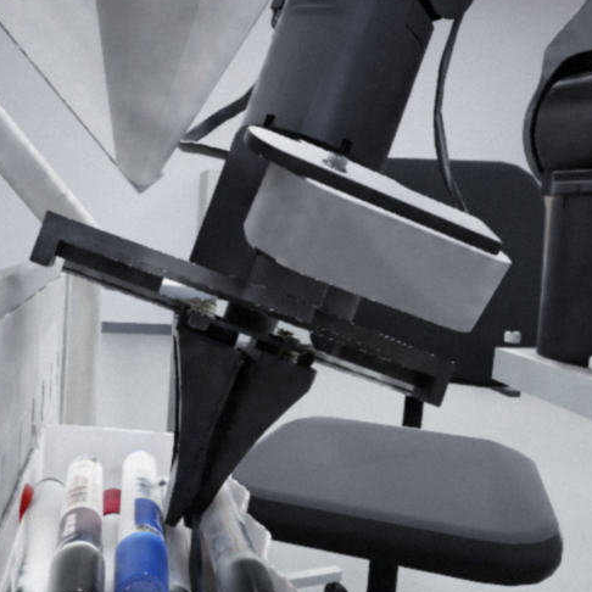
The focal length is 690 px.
Query: Seen from the camera, which is farther off, pixel (528, 369) or pixel (234, 261)?
Result: pixel (528, 369)
Query: Seen from the camera, which is farther off, the pen near (219, 543) or pixel (353, 519)?
Result: pixel (353, 519)
Query: Seen from the camera, which is farther off, pixel (508, 286) or the marker near (84, 487)?
Result: pixel (508, 286)
Query: Seen from the camera, which is farther off, pixel (503, 519) or pixel (165, 264)?
Result: pixel (503, 519)
Query: Give me the range from the camera to pixel (412, 567).
Result: ~80.8cm
Query: How far does the office chair near (503, 498) lie from the point of view of this shot?
Result: ~90.5cm
Query: Kindly provide the distance between the office chair near (503, 498) and pixel (234, 261).
Result: ~78.9cm
